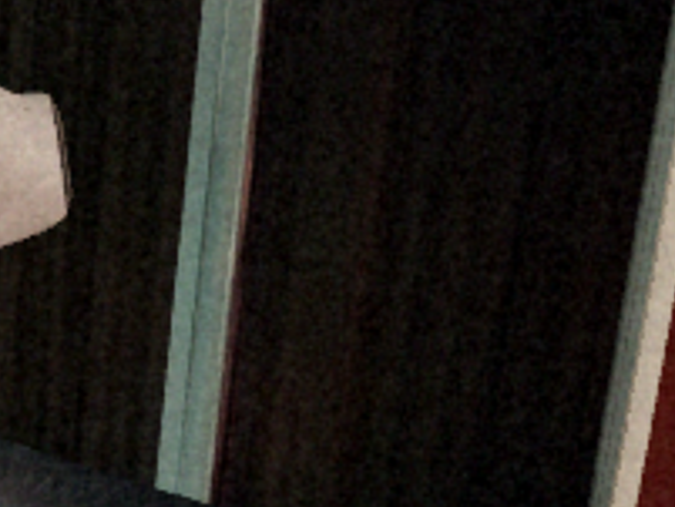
### Range to the surface at x=307, y=182? Answer in meters.
1.38 metres

### Estimate depth: the surface at x=391, y=219. Answer in meters.
1.40 metres

### Which of the surface at x=522, y=35 and the surface at x=8, y=162 is the camera farther from?
the surface at x=522, y=35

### depth of the surface at x=290, y=125
Answer in meters.
1.36 metres

### Along the viewing direction, how far away is the surface at x=555, y=119? Answer in meters.
1.37 metres

### Where along the depth axis is the surface at x=303, y=18, counting from the camera? Answer in meters.
1.33 metres

### How far from the surface at x=307, y=182 is the surface at x=8, y=162? Answer in meters.
0.56 metres

